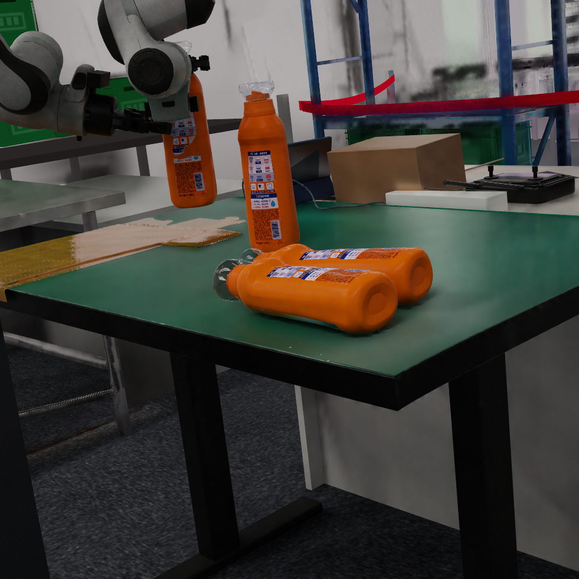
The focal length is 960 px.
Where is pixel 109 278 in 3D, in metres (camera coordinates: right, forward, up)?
(-0.314, 1.679, 0.019)

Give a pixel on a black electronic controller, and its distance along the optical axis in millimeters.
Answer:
(543, 192), 1979 millimeters

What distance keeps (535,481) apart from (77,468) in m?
1.408

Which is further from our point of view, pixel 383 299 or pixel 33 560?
pixel 33 560

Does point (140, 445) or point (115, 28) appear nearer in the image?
point (115, 28)

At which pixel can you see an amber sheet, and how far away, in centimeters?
(98, 245), 198.2 centimeters

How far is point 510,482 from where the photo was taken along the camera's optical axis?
63.04 inches

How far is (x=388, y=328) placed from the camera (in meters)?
1.222

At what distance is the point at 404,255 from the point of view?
1.289m

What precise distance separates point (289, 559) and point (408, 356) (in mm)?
1254

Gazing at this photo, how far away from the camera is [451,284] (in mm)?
1395

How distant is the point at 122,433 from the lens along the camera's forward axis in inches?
120.90

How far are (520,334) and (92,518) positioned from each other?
1634 mm

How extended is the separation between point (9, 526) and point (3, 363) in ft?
0.727

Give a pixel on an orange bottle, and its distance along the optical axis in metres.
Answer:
[303, 300], 1.237 metres

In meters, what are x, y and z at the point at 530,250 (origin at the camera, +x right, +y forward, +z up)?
(0.385, 1.540, 0.062)

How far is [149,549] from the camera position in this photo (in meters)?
2.348

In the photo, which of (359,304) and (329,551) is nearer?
(359,304)

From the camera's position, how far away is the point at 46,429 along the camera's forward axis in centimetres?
320.2

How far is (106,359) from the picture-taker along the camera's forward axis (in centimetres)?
301.6
